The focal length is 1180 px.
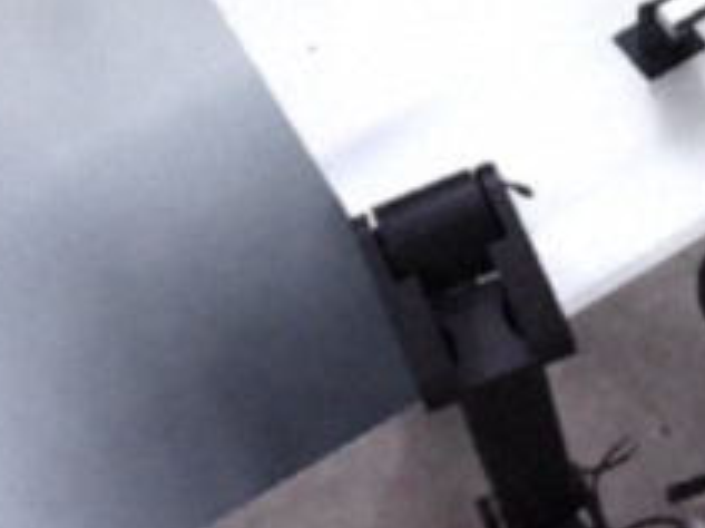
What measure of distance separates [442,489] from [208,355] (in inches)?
39.48

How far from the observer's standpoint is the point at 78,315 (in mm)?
1997

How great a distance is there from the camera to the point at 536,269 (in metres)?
0.61

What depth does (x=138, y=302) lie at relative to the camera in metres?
1.98

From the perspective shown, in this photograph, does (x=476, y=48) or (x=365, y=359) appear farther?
(x=365, y=359)

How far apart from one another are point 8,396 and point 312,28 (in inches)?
41.05

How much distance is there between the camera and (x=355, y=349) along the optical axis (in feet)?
6.09

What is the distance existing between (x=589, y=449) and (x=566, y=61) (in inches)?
14.64

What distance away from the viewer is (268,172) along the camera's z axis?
80.39 inches

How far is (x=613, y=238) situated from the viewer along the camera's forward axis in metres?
1.01

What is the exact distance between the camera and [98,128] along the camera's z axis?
2.17m

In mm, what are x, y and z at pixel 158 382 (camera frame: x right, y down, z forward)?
(-310, 189, 1907)

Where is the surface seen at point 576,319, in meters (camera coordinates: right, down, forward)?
(0.188, 0.046, 0.992)

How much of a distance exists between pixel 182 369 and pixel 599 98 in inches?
40.29

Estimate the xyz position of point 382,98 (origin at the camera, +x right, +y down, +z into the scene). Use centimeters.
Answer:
(2.9, -15.8, 112.4)

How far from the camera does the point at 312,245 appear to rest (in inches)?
77.06

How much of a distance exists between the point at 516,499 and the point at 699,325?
30.4cm

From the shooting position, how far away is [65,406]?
6.319ft

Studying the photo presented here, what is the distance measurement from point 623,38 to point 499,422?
55.0 centimetres
